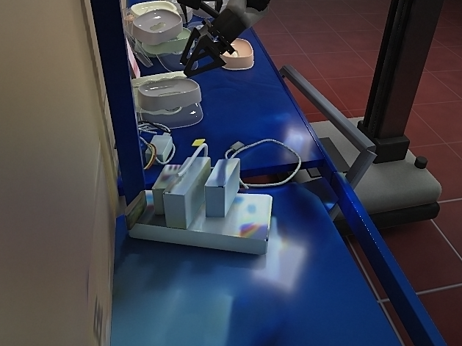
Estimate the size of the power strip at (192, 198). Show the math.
Physical span ≈ 20.4 cm
Edge pixels: (140, 192), (270, 209)
Span in pixels = √((270 - 140)² + (209 - 192)²) = 131 px
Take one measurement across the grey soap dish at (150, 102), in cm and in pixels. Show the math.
Physical span ≈ 13.6 cm
Edge pixels: (137, 99), (200, 90)
Span in pixels = √((200 - 137)² + (99 - 90)²) = 64 px
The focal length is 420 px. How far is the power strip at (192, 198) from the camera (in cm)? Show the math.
Depth = focal length × physical span / span in pixels = 420 × 20.4 / 131 = 65.4 cm
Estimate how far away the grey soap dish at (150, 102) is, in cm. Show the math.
Depth = focal length × physical span / span in pixels = 420 × 13.6 / 64 = 89.2 cm
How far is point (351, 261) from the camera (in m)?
0.64
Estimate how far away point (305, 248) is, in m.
0.66
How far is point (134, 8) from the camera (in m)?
1.27
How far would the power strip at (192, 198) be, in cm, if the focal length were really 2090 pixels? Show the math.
Depth = focal length × physical span / span in pixels = 2090 × 20.4 / 131 = 325.5 cm
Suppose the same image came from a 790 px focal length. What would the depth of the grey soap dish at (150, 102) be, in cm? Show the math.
Depth = focal length × physical span / span in pixels = 790 × 13.6 / 64 = 167.9 cm
